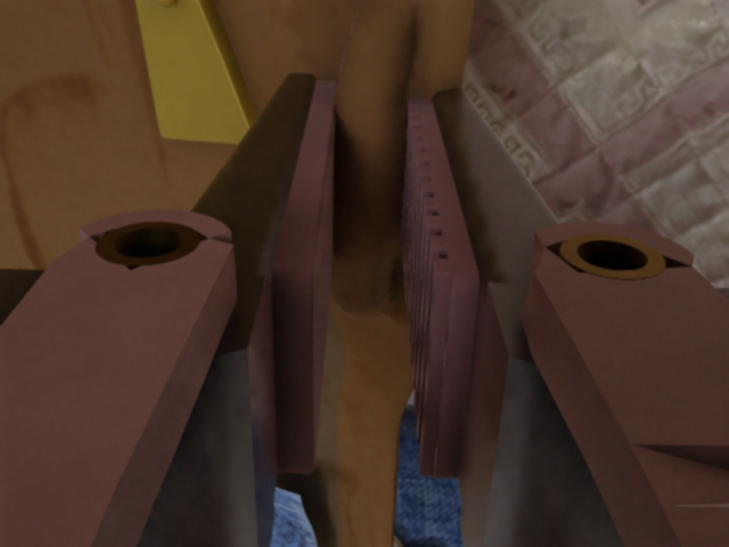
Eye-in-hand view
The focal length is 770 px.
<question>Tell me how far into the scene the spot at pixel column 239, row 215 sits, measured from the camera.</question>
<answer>62 mm</answer>
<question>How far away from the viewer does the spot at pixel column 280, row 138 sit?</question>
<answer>80 mm</answer>
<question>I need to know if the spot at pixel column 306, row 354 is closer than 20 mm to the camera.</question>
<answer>no</answer>
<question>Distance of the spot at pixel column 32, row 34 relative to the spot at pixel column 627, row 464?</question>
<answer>174 mm</answer>
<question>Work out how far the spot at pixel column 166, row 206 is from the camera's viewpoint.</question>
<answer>176 mm</answer>
